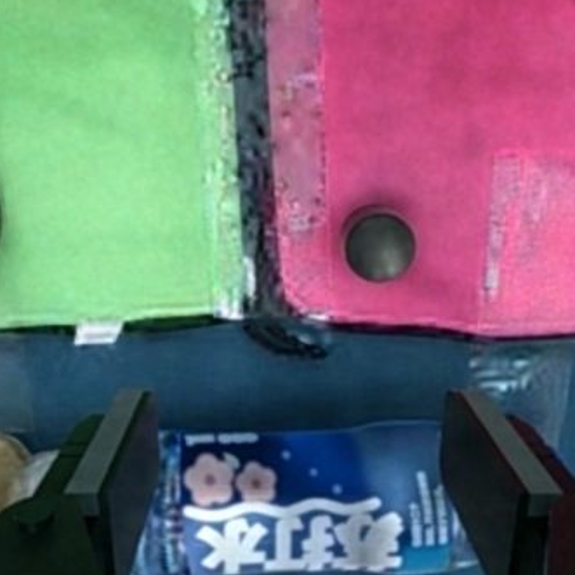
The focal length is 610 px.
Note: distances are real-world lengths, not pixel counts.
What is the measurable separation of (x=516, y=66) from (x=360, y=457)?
18.7 centimetres

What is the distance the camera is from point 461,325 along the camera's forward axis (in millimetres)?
306

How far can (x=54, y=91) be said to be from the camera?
26.9 centimetres

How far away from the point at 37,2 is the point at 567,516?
0.901 ft

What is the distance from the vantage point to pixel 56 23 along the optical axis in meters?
0.261

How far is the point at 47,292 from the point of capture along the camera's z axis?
0.977ft

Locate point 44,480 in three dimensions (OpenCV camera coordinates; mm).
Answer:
(-40, 32, 98)

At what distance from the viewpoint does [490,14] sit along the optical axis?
263 mm

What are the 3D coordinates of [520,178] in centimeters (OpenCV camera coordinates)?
(10.8, -5.1, 28.4)

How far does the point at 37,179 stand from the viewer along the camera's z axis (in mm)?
281

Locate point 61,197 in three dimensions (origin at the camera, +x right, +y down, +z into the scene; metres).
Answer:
(-0.107, -0.043, 0.284)

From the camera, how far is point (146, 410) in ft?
0.381

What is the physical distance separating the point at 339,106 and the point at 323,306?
0.095 meters

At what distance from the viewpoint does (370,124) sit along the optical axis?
276 mm

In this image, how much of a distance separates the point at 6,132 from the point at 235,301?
0.132 meters

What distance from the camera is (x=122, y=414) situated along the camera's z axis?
112 millimetres
